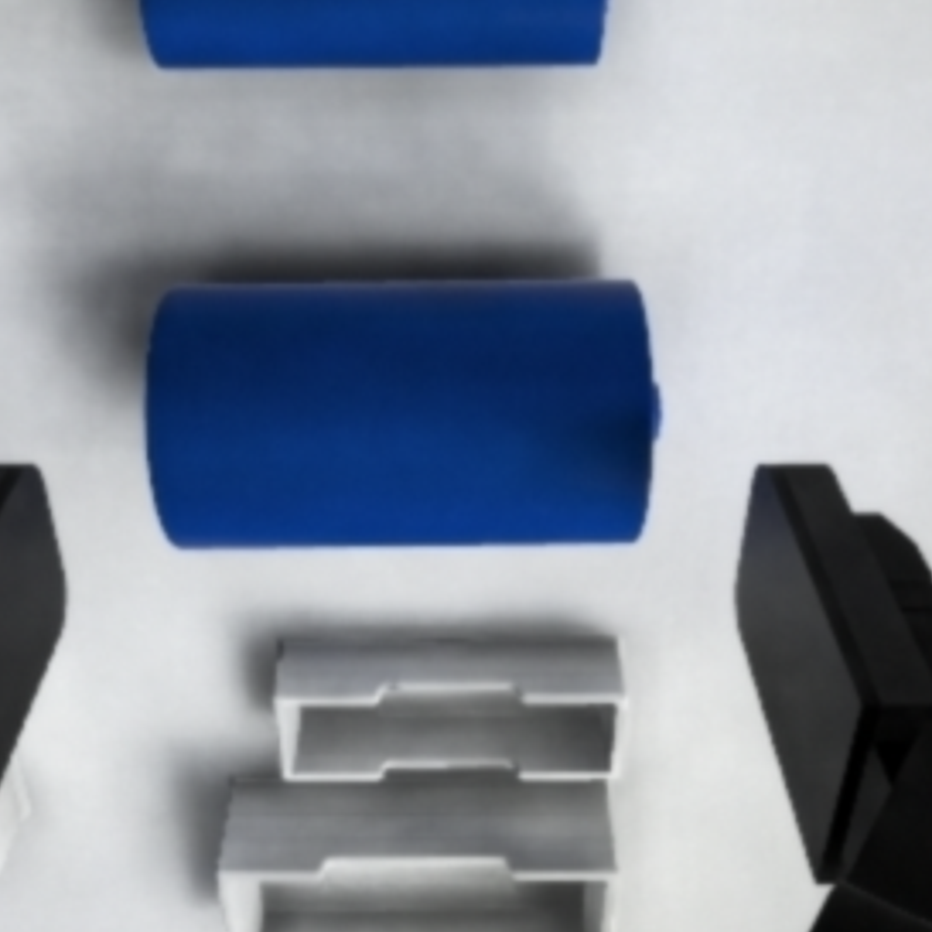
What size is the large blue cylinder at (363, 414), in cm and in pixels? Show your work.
Actual span ≈ 5.8 cm
Opposite edges: (144, 417), (662, 410)
Span in the image = √((662 - 144)² + (417 - 410)²) = 518 px
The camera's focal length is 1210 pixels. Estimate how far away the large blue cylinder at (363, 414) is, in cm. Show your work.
Distance = focal length · actual span / span in the image = 1210 · 5.8 / 518 = 13.5 cm
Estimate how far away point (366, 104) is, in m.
0.15
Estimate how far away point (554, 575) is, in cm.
18.8
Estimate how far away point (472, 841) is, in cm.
20.1
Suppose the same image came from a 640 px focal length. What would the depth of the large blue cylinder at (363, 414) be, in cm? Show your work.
Distance = focal length · actual span / span in the image = 640 · 5.8 / 518 = 7.2 cm
